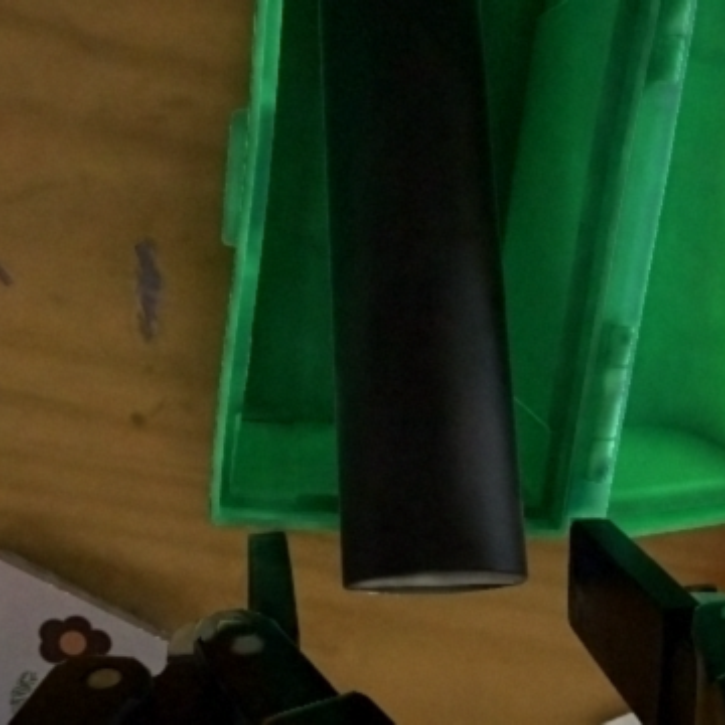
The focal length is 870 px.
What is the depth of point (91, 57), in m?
0.219
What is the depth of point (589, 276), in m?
0.182
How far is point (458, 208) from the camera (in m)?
0.183
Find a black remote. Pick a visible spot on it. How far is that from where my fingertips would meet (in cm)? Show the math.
Where the fingertips would meet: at (422, 567), depth ≈ 16.7 cm
Black remote: at (446, 311), depth ≈ 17.7 cm
Ahead = object depth − fingertip depth = 17.7 − 16.7 = 1.0 cm
Right of the fingertips ≈ 0.6 cm
Down from the fingertips ≈ -5.0 cm
Distance = √(ahead² + right² + down²) = √(1.0² + 0.6² + (-5.0)²) = 5.1 cm
